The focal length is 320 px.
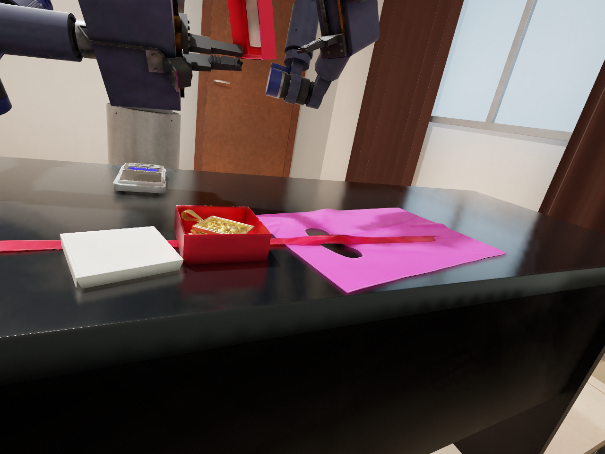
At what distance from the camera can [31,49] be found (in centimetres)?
33.4

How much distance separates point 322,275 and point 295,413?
163 millimetres

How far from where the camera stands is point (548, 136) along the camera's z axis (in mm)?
1549

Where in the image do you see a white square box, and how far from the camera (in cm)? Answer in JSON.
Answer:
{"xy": [97, 256], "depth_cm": 24.2}

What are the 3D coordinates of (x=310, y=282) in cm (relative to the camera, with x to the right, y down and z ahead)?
(0.7, 4.9, 28.0)

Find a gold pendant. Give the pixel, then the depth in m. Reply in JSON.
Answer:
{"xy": [208, 223], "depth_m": 0.314}

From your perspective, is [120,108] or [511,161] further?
[511,161]

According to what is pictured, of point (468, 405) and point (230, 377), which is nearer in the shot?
point (230, 377)

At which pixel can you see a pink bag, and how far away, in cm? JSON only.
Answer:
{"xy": [389, 268], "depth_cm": 33.1}

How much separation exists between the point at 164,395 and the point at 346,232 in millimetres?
260

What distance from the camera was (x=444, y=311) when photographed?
15.42 inches

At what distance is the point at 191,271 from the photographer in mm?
264

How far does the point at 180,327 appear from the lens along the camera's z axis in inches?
8.42

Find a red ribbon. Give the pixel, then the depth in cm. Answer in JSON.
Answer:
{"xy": [38, 243], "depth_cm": 26.0}

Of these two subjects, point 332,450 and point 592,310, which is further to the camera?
point 592,310

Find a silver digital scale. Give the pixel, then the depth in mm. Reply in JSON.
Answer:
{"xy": [135, 178], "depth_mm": 429}

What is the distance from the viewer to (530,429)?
0.795 metres

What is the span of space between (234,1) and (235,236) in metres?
0.295

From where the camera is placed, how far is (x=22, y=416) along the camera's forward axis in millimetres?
218

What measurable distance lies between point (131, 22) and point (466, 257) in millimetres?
459

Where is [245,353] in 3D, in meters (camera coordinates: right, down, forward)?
(-0.050, 0.110, 0.281)

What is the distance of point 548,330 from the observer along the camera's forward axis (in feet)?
1.821
